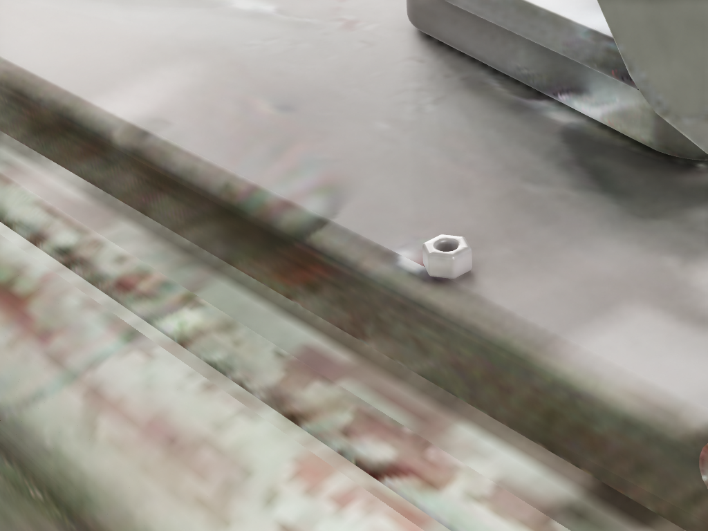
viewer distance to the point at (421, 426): 27 cm.
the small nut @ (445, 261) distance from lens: 27 cm.
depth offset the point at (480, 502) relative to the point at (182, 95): -12 cm.
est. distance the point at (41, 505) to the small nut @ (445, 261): 13 cm.
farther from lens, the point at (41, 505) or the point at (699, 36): The point at (41, 505).
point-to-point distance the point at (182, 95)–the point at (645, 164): 13 cm.
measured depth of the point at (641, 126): 31 cm.
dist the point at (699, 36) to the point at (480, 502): 12 cm.
